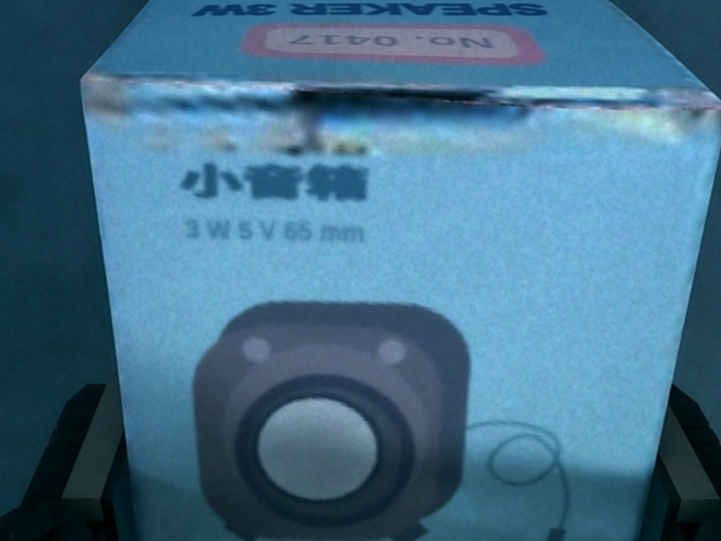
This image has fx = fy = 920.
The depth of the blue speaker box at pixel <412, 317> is 4.4 inches.
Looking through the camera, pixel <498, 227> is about 4.2 inches away.
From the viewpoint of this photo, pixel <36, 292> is 8.5 inches away.
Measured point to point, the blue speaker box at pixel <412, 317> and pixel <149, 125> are 1.5 inches apart.
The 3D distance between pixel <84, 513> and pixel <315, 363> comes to 1.4 inches.
